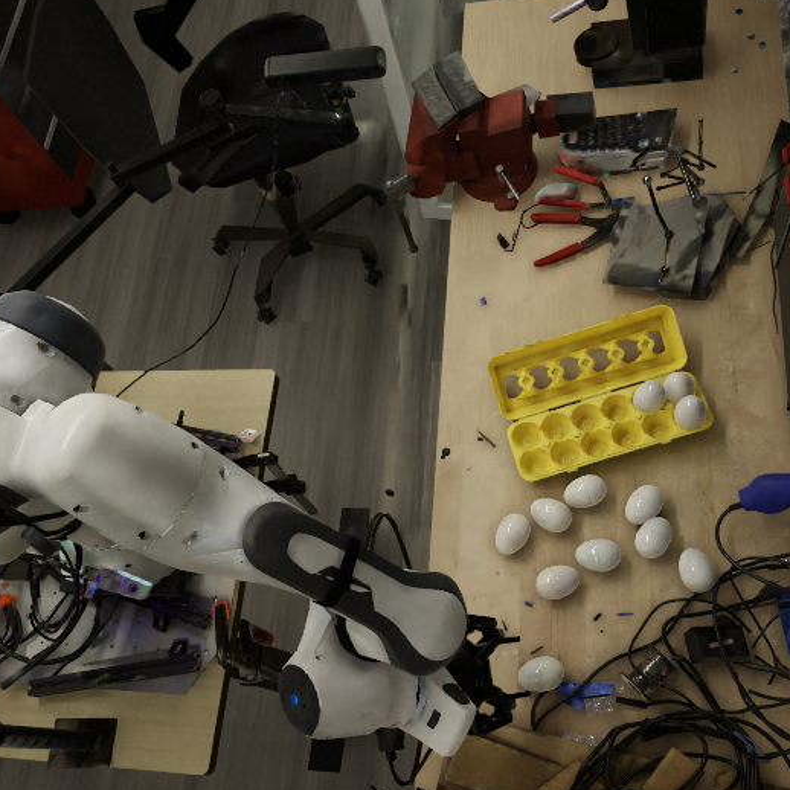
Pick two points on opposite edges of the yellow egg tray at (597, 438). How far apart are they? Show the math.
Real size ≈ 26.6 cm
Edge pixels: (513, 419), (682, 367)
Size in pixels = √((682 − 513)² + (419 − 367)²) = 177 px
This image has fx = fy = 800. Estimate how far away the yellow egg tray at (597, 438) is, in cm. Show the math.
Depth = focal length × real size ÷ size in pixels = 800 × 26.6 ÷ 177 = 120.2 cm
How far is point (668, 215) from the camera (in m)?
1.305
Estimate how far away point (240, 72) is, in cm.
229.2
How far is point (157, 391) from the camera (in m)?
1.439
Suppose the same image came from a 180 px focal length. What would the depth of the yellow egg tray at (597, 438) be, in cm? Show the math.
Depth = focal length × real size ÷ size in pixels = 180 × 26.6 ÷ 177 = 27.1 cm
